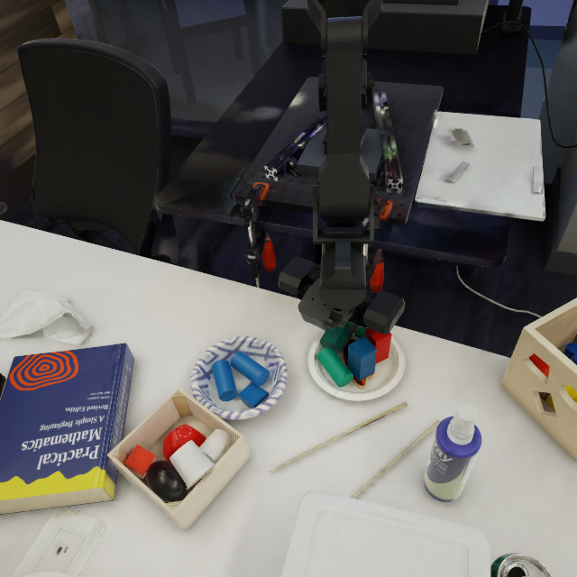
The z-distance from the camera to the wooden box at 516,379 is 29.4 inches.
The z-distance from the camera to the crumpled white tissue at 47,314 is 35.4 inches.
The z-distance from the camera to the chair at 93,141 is 48.5 inches.
